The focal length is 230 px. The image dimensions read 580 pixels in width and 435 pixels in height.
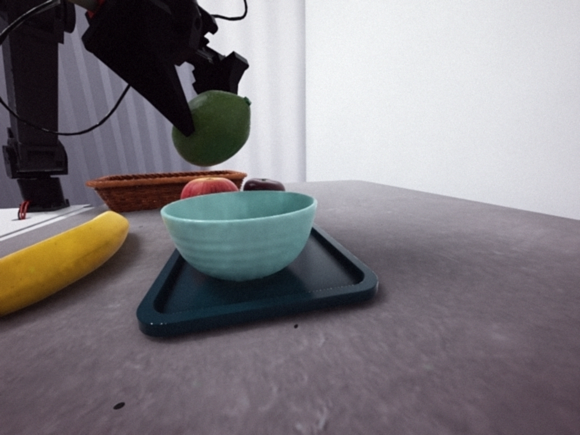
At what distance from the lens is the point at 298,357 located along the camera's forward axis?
0.115 metres

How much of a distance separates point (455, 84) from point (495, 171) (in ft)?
0.731

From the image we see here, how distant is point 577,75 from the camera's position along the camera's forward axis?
33.4cm

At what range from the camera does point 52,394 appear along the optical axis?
100mm

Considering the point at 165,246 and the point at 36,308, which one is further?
the point at 165,246

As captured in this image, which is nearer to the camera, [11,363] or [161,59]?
[11,363]

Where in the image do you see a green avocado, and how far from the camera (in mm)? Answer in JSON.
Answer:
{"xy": [231, 114], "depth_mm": 184}

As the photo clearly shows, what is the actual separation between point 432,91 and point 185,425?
74.5cm

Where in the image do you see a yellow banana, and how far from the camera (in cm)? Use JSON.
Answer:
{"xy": [84, 248], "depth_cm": 18.5}

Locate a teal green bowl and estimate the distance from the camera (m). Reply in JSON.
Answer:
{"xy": [252, 224], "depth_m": 0.133}

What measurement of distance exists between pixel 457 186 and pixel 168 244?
60.1 centimetres

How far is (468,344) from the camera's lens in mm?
121

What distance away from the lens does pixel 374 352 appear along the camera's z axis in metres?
0.118

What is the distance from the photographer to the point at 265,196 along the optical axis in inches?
9.55

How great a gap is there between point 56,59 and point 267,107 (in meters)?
1.268

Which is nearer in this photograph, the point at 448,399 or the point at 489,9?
the point at 448,399

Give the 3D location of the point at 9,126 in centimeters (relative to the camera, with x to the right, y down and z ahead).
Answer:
(-151.6, -49.4, 124.0)

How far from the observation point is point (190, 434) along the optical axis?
0.277 ft

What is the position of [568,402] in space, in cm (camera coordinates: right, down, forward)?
(11.1, 7.4, 9.2)

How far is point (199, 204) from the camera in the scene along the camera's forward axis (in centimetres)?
21.8
